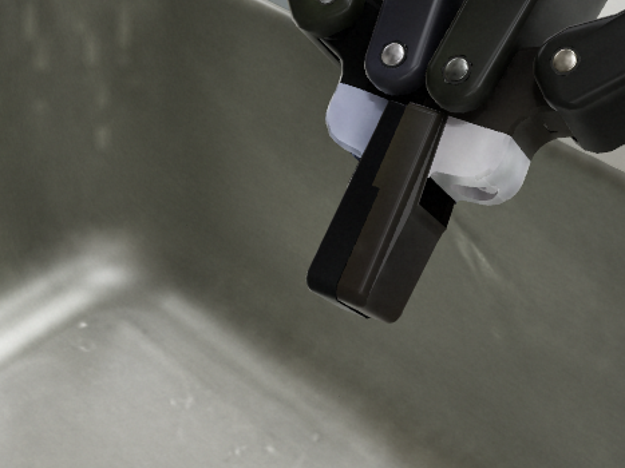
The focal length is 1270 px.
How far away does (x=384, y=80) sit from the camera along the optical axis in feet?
0.75

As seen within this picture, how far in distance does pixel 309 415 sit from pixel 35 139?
228mm

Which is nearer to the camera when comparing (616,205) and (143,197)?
(616,205)

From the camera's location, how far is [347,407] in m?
0.71

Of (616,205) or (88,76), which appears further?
(88,76)

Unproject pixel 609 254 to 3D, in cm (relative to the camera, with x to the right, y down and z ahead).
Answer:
(12.2, 0.9, 53.8)

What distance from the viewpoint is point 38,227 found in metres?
0.78

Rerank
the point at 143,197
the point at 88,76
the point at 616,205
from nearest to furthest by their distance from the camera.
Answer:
the point at 616,205
the point at 88,76
the point at 143,197

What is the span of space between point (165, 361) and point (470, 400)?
0.639 feet

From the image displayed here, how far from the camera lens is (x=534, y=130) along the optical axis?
22.9cm

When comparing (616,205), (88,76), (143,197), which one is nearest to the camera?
(616,205)

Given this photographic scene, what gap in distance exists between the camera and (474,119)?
0.23 meters

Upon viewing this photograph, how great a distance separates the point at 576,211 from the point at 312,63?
15.3cm

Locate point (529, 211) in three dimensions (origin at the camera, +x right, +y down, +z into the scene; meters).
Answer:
(0.093, -0.009, 0.561)

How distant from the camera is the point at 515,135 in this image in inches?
8.88

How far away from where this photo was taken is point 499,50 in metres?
0.22

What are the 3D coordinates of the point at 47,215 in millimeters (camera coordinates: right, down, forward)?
(-163, -11, 776)

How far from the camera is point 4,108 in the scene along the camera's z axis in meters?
0.72

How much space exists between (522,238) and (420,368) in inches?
4.93

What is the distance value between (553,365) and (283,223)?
17.9 cm

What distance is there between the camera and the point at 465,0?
227 millimetres

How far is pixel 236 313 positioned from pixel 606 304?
26.8 centimetres
